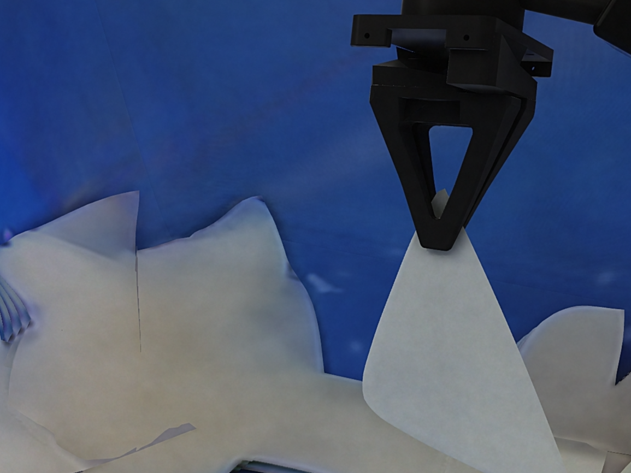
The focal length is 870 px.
The surface at (579, 341) — depth, in centimetres? A rough figure will do.
51 centimeters
In this picture, how far from the camera is the surface at (463, 59), in centimetres? A rough figure will do.
36 centimeters
Quick one: depth of the surface at (39, 39), in centimetres? A rough figure will do.
57 centimeters
